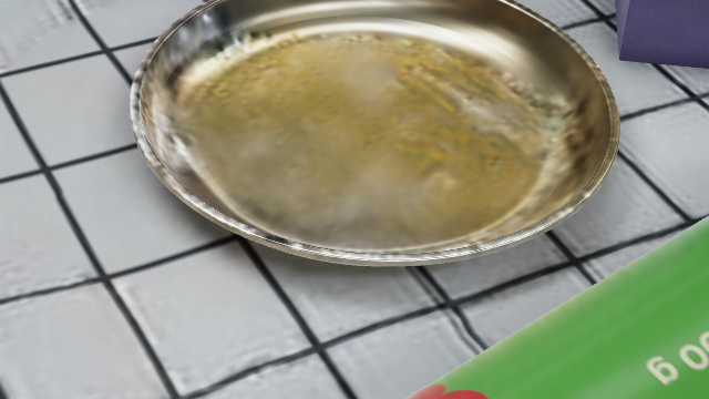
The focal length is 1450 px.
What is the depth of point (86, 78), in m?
0.45
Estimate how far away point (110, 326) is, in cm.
36.5
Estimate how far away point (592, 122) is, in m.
0.42
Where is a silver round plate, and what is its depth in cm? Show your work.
Pixel: (475, 162)
Edge pixels: (132, 132), (620, 132)
Apparent size = 620 − 132 = 488 px
Real size ≈ 13.9 cm
Depth = focal length × real size / apparent size = 1450 × 13.9 / 488 = 41.3 cm
